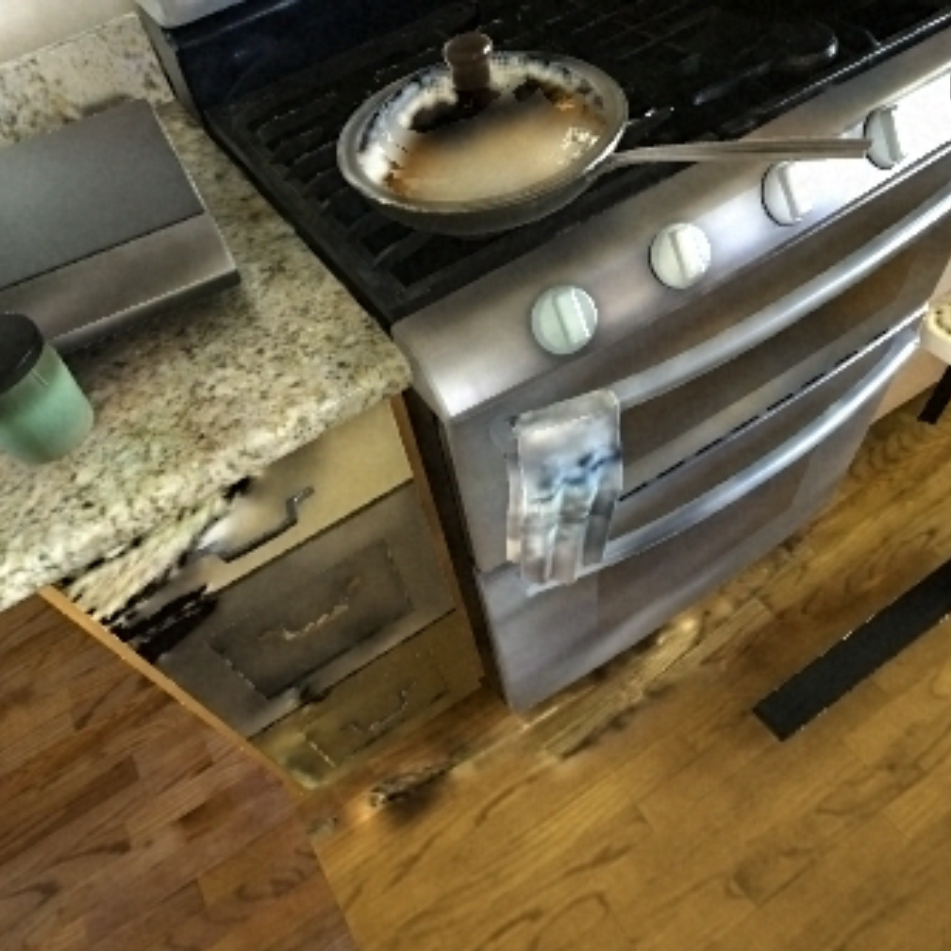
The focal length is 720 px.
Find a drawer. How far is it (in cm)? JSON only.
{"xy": [247, 675], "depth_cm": 86.8}
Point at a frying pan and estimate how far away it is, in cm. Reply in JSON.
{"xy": [525, 210], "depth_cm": 60.9}
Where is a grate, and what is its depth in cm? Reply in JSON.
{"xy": [595, 21], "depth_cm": 84.6}
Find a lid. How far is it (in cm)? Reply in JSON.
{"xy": [479, 106], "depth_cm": 61.7}
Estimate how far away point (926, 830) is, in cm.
116.6
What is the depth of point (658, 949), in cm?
112.9
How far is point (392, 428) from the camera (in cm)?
70.0
